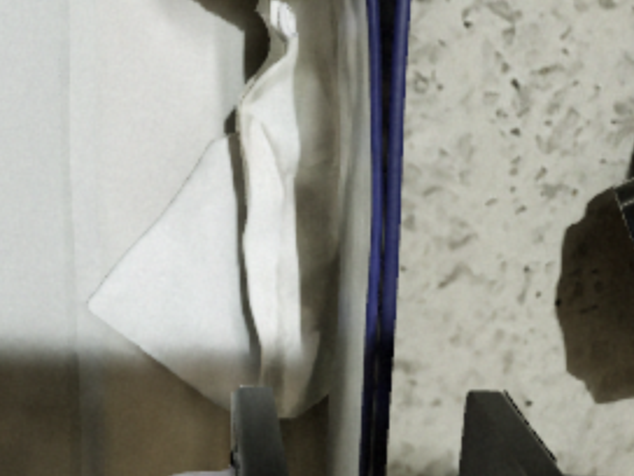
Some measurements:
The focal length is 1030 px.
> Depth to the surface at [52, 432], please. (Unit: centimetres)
about 20.9 cm
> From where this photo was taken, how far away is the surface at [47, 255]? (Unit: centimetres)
about 20.1 cm
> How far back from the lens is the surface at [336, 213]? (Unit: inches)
about 8.4 in
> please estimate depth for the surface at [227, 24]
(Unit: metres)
about 0.202 m
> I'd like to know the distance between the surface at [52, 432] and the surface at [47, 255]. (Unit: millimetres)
about 38 mm
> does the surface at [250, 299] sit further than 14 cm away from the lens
yes
